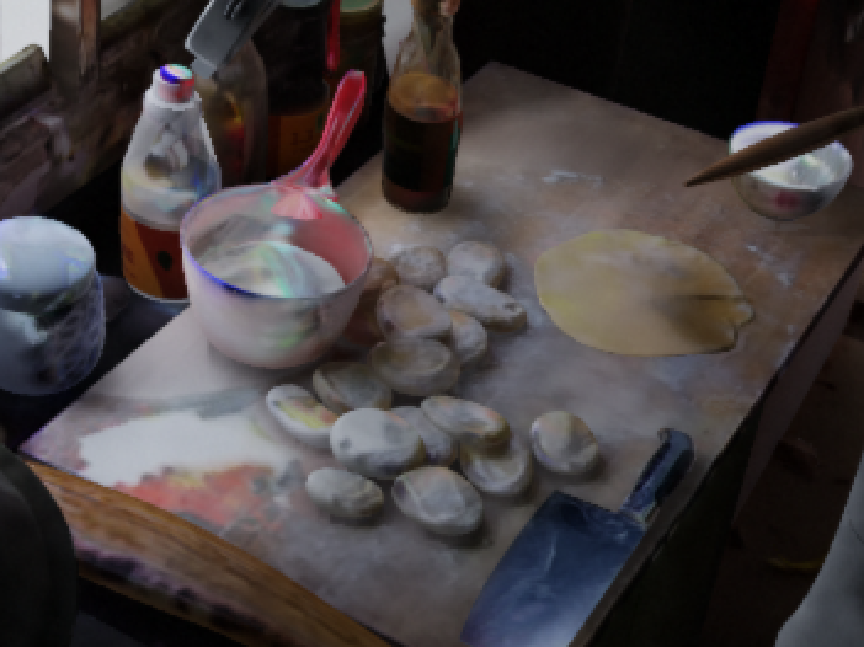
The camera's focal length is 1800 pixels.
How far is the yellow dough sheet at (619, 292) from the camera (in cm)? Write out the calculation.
True span ≈ 18.7 cm
Endpoints: (536, 292), (742, 292)
Span in pixels = 742 - 536 = 206 px
Distance from the camera = focal length * true span / span in pixels = 1800 * 18.7 / 206 = 163.4 cm
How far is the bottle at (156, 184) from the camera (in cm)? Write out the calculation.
True span ≈ 7.6 cm
Endpoints: (121, 174), (203, 198)
Span in pixels = sqrt((203 - 121)^2 + (198 - 174)^2) = 85 px
Distance from the camera = focal length * true span / span in pixels = 1800 * 7.6 / 85 = 160.9 cm
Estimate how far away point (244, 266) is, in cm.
154.5
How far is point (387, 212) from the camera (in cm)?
171.4
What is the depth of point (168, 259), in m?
1.570
